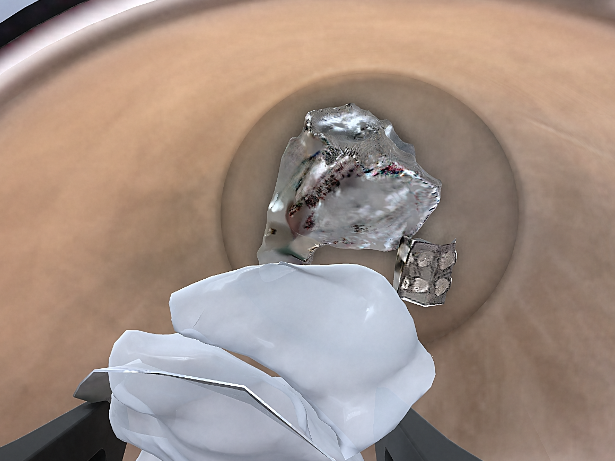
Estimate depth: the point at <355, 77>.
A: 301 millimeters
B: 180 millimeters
A
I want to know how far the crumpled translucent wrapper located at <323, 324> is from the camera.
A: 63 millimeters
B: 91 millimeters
B
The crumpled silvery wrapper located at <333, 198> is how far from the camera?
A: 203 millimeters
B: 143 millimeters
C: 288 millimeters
C
